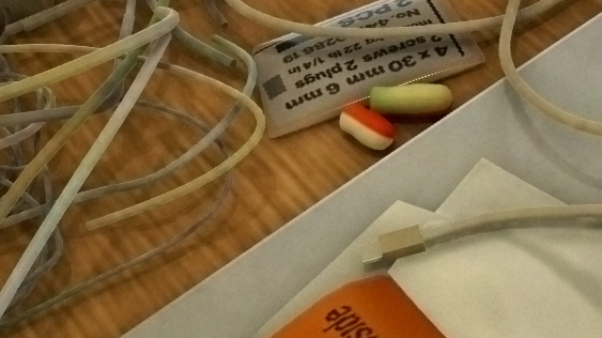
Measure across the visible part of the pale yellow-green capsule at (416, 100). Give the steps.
Physical size ≈ 2.9 cm
Edges: (369, 100), (452, 100)
Size in pixels = 452 - 369 = 83 px
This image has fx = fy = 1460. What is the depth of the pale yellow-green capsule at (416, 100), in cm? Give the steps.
Distance from the camera = focal length × physical size / size in pixels = 1460 × 2.9 / 83 = 51.0 cm
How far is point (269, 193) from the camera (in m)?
0.512
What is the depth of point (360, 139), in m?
0.510
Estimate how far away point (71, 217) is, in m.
0.528
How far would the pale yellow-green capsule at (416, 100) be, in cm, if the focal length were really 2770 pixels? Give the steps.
Distance from the camera = focal length × physical size / size in pixels = 2770 × 2.9 / 83 = 96.8 cm
